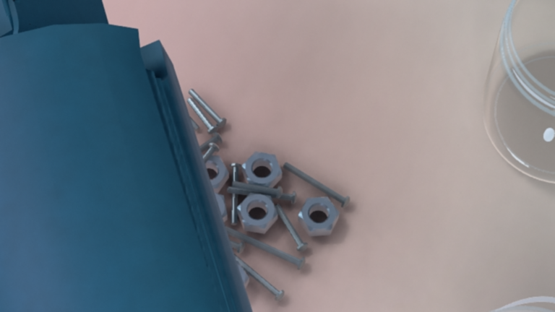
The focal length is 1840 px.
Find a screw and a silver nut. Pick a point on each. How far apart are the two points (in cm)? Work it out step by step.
Screw: at (294, 196), depth ≈ 92.2 cm
Silver nut: at (243, 211), depth ≈ 91.5 cm
Difference in the image plane ≈ 2.6 cm
Depth difference = 92.2 - 91.5 = 0.7 cm
Total distance = √(difference in the image plane² + depth difference²) = √(2.6² + 0.7²) = 2.7 cm
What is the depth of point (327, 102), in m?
0.949
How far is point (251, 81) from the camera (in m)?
0.953
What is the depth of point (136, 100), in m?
0.410
